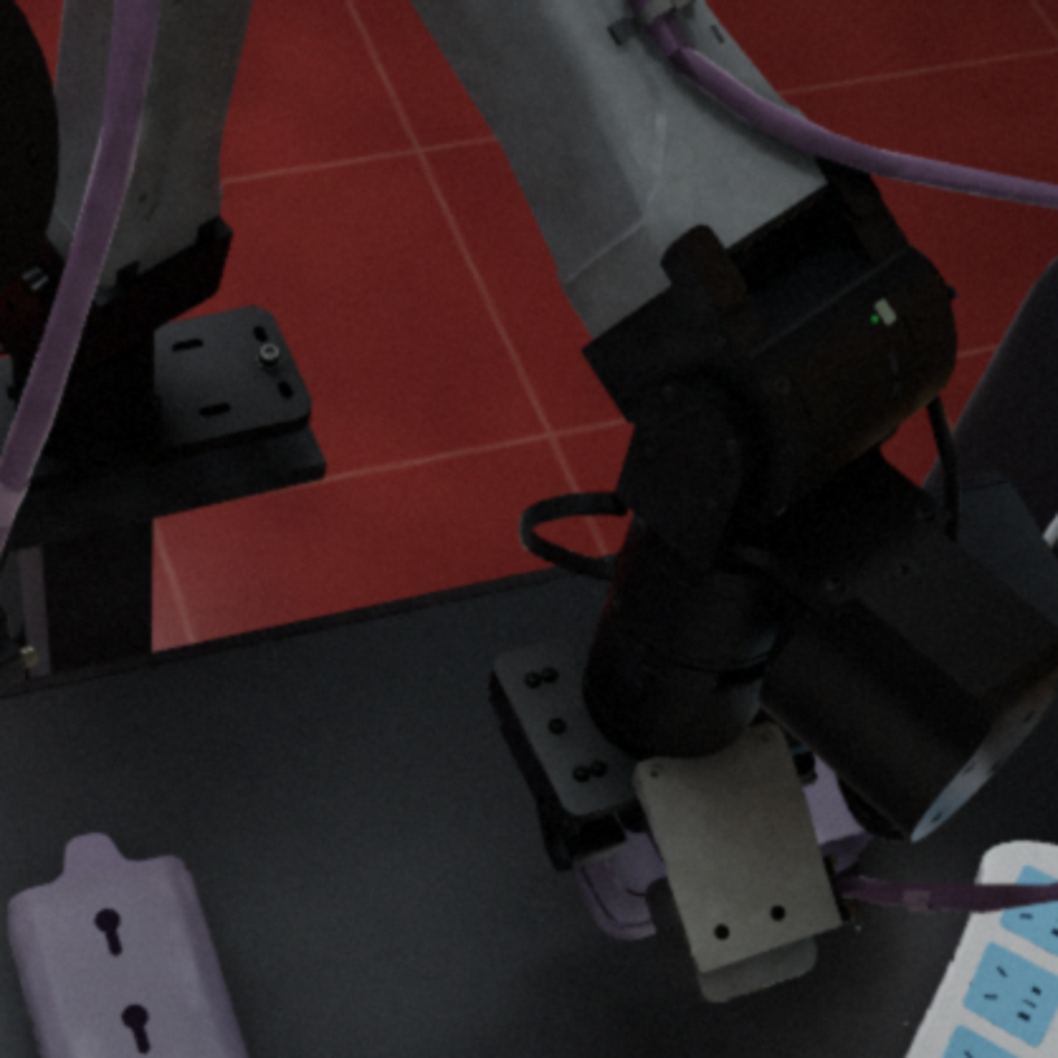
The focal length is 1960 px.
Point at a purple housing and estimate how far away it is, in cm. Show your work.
Position in the image: (170, 1036)
Edges: (32, 1026), (222, 972)
Apparent span = √((222 - 32)² + (1026 - 972)²) = 198 px
Physical span ≈ 7.4 cm
Depth = focal length · physical span / apparent span = 1960 · 7.4 / 198 = 73.3 cm
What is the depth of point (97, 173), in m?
0.325
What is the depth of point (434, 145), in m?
2.096
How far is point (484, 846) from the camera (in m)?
0.829
